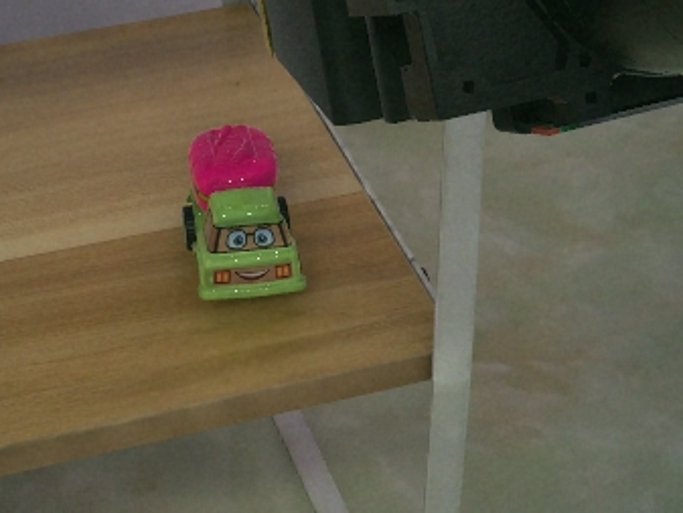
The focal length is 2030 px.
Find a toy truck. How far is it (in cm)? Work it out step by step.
Position in the image: (250, 228)
Edges: (182, 226), (285, 202)
Size in pixels = √((285 - 182)² + (226 - 202)²) = 106 px
Actual size ≈ 3.2 cm
Distance from the camera = focal length · actual size / size in pixels = 2030 · 3.2 / 106 = 61.3 cm
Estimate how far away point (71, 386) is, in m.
0.564
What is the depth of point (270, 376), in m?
0.567
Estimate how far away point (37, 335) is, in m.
0.581
